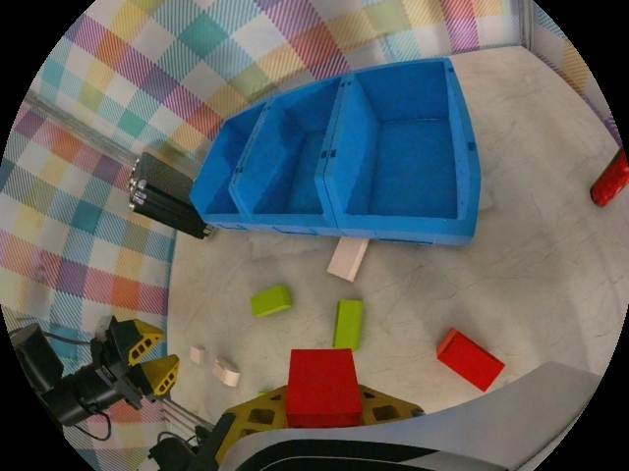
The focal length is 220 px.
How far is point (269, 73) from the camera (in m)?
0.407
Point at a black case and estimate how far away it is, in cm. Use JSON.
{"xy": [167, 187], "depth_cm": 39.0}
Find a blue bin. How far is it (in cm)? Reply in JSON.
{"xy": [383, 180], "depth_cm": 31.0}
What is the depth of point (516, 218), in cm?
19.7
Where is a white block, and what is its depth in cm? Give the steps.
Pixel: (347, 252)
Opposite edges: (339, 276), (355, 237)
Apparent size = √((355 - 339)² + (276 - 237)²) = 42 px
True size ≈ 5.3 cm
Distance from the camera = focal length × true size / apparent size = 220 × 5.3 / 42 = 27.8 cm
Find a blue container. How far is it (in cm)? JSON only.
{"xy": [294, 203], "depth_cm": 38.2}
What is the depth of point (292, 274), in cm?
33.9
